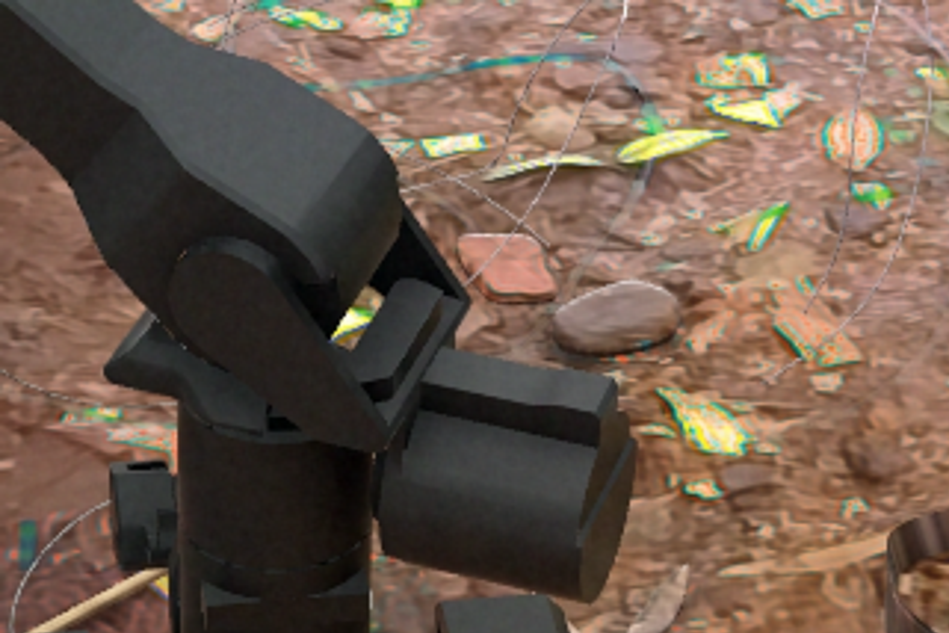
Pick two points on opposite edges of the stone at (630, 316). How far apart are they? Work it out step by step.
Physical size ≈ 5.4 cm
Edges: (553, 336), (676, 305)
Apparent size = √((676 − 553)² + (336 − 305)²) = 127 px
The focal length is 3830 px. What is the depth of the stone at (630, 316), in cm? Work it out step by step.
Distance from the camera = focal length × physical size / apparent size = 3830 × 5.4 / 127 = 162.9 cm
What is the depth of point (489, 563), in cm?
108.9
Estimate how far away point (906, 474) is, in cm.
148.4
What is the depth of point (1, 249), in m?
1.578
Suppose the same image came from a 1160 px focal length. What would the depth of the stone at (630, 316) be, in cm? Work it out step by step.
Distance from the camera = focal length × physical size / apparent size = 1160 × 5.4 / 127 = 49.3 cm
